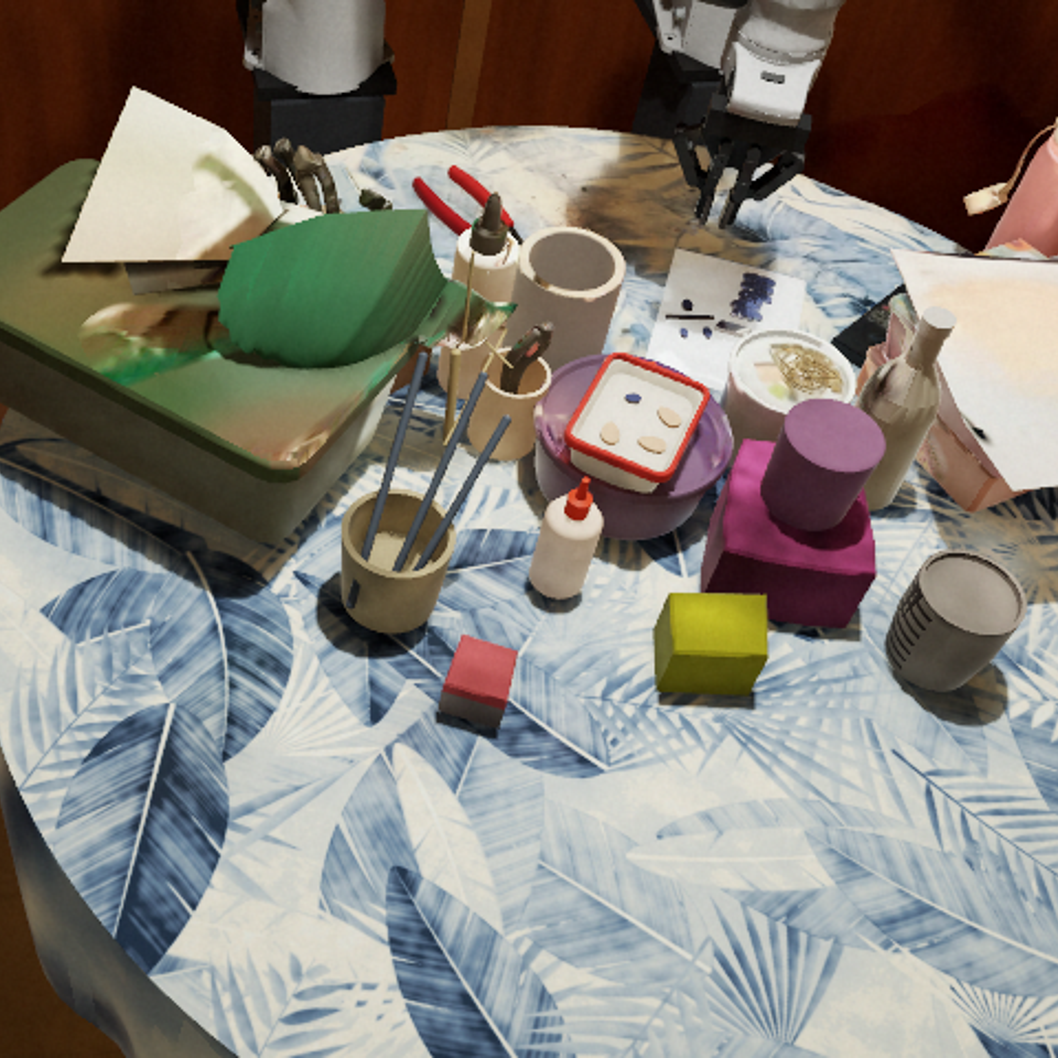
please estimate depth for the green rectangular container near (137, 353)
about 1182 millimeters

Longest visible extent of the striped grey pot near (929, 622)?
about 123 millimeters

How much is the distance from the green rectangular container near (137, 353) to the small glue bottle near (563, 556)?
about 400 millimeters

